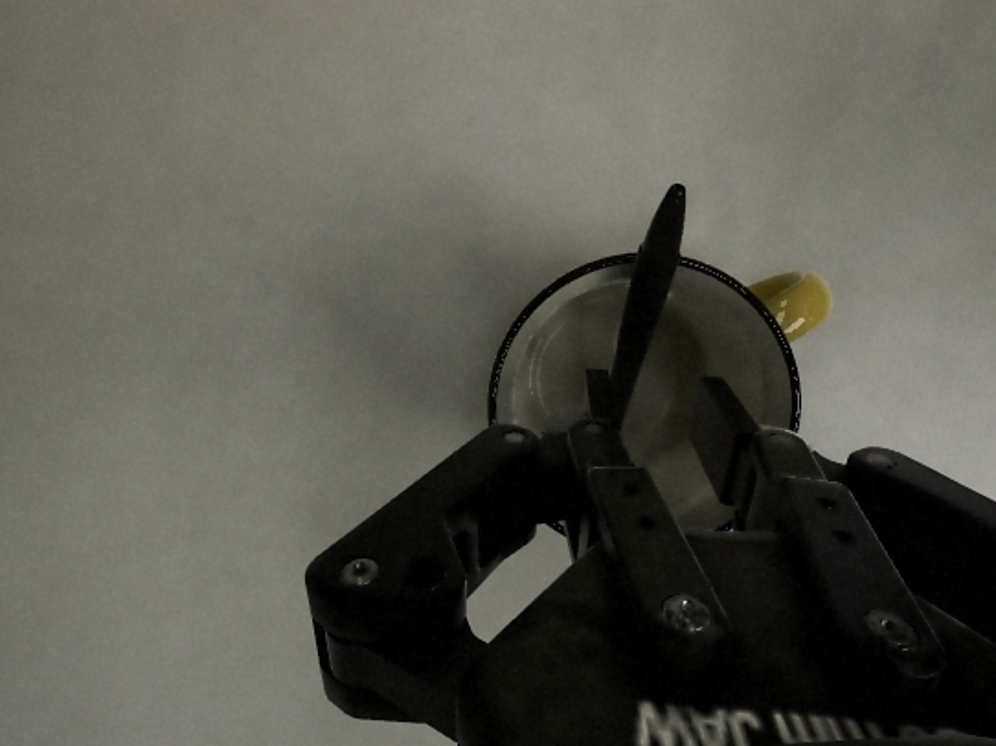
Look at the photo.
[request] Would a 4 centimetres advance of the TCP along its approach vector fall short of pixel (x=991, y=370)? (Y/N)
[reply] Y
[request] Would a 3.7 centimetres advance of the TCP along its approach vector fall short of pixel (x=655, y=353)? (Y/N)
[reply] Y
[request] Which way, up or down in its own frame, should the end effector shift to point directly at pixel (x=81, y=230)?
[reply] up
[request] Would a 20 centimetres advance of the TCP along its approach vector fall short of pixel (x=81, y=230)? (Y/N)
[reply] N
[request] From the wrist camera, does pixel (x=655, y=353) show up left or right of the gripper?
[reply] right
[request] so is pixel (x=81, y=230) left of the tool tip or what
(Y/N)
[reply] Y
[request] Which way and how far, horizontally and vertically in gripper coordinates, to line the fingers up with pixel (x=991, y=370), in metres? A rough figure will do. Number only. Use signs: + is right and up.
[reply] (0.17, -0.02)
